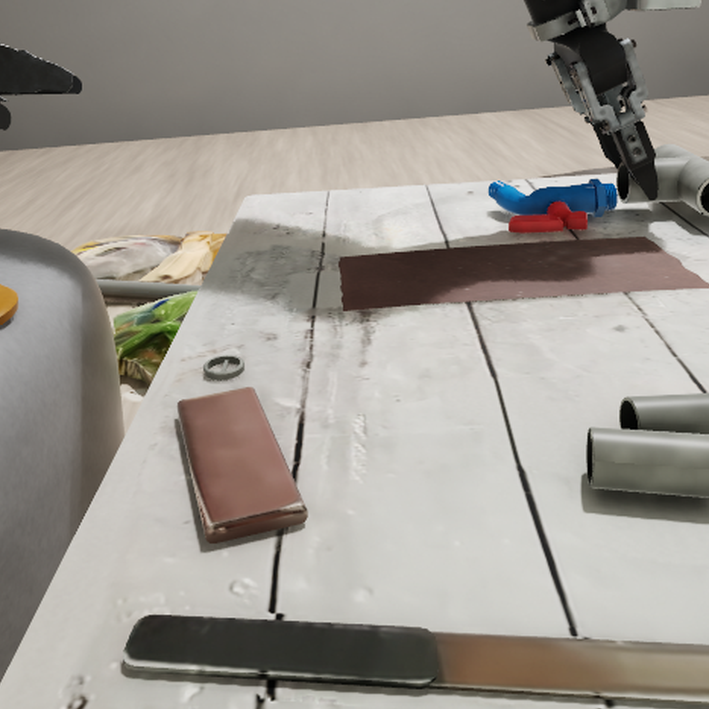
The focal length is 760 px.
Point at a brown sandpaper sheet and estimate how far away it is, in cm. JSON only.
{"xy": [422, 281], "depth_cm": 47.9}
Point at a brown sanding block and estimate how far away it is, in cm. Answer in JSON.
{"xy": [234, 445], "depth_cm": 30.9}
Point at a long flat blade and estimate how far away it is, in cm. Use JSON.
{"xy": [346, 647], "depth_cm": 21.6}
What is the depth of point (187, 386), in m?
0.377
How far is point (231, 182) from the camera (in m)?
1.910
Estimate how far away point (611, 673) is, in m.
0.202
